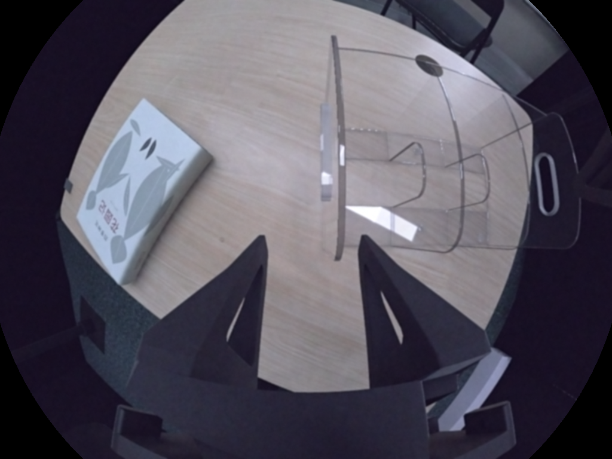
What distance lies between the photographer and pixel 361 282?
105 mm

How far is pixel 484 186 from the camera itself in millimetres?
235

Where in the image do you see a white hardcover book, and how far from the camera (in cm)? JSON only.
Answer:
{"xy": [110, 213], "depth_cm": 21.0}

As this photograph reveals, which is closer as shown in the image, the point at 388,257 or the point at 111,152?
the point at 388,257

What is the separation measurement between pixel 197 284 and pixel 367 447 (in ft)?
0.866

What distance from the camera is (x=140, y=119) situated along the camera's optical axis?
8.18 inches

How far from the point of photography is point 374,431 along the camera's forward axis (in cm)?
2.8

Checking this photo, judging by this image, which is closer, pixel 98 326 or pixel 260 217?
pixel 260 217

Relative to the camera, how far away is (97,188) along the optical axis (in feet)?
0.688

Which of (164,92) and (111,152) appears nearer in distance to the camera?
(111,152)

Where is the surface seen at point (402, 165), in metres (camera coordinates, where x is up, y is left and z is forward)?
(0.076, -0.115, 0.239)

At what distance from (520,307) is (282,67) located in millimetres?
1516

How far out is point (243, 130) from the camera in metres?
0.244

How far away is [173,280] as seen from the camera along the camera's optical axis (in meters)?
0.245

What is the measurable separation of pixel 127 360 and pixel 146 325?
16.58 inches

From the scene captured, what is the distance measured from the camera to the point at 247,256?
0.282 feet

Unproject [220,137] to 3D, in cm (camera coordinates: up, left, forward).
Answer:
(11.5, 10.6, 24.5)

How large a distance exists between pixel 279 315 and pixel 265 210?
4.80 inches
